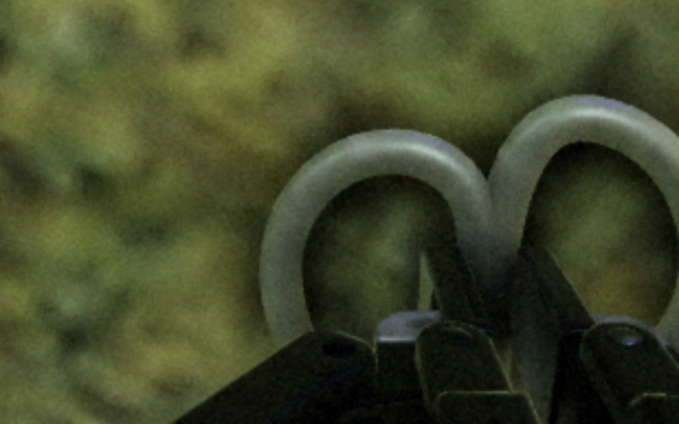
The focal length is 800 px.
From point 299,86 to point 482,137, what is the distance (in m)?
0.039

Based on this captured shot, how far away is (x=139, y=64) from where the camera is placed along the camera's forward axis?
16.0 cm

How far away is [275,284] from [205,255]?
0.061ft

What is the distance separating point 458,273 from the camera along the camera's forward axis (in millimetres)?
152

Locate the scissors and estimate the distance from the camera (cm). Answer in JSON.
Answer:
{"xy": [477, 233], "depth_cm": 16.2}

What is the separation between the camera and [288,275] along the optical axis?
0.543ft

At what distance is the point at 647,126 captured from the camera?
155 millimetres

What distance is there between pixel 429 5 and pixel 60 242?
0.092 m

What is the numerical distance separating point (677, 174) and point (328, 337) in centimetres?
8.0

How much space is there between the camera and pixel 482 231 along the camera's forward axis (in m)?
0.162

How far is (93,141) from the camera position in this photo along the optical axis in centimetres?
16.5

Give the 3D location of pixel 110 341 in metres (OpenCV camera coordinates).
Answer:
(-0.052, 0.030, 0.180)

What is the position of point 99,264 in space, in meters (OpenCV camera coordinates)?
(-0.053, 0.012, 0.174)

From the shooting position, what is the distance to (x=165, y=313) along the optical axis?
0.584ft

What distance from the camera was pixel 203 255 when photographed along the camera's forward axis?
174 mm
